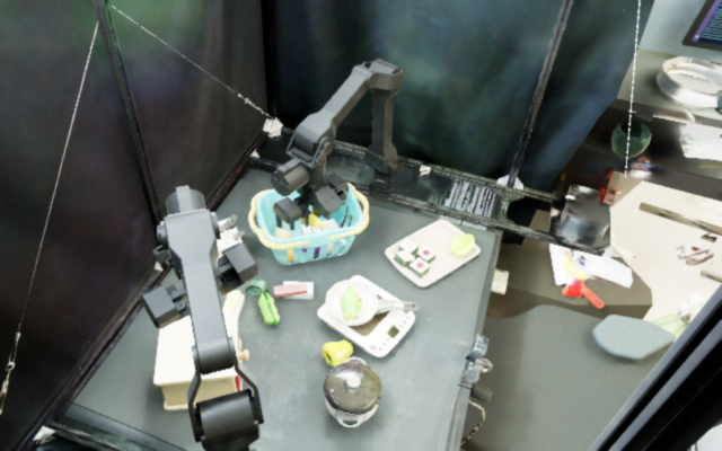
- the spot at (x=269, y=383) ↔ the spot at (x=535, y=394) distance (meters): 0.69
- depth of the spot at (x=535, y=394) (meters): 1.43
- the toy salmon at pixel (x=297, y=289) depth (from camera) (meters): 1.30
